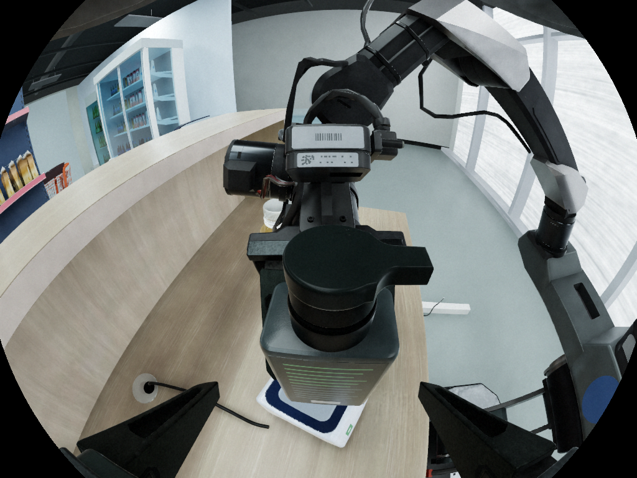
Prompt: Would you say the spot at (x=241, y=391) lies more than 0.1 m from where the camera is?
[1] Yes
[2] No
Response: [1]

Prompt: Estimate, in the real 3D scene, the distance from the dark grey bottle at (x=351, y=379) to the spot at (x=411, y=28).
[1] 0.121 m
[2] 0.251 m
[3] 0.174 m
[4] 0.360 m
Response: [2]

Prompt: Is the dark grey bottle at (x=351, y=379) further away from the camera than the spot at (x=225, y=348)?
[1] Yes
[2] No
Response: [2]

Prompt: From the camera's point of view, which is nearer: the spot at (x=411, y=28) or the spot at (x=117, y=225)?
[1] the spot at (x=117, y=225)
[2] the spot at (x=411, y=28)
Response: [2]

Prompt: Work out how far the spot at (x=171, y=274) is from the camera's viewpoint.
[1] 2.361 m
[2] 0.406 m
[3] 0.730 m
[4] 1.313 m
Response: [2]

